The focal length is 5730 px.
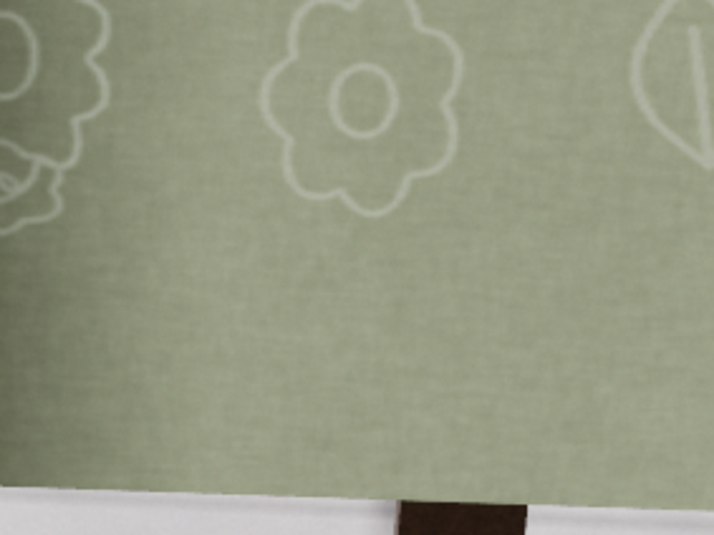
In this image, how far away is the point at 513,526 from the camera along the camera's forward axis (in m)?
1.800

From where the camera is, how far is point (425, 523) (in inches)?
70.85

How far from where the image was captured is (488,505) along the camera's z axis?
1.794 metres

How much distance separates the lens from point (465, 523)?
1799mm

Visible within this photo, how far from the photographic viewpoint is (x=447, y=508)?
1.795 m

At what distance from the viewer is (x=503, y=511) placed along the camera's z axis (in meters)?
1.795

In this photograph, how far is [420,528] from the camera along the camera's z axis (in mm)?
1801

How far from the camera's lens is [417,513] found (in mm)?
1797
